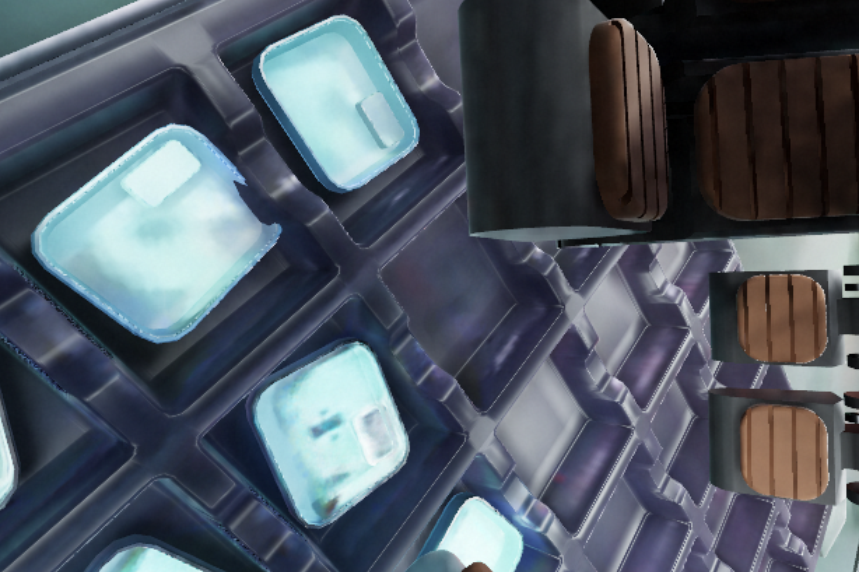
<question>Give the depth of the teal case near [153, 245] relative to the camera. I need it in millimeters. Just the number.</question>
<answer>136</answer>
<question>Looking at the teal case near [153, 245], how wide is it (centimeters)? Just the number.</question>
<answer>4.5</answer>
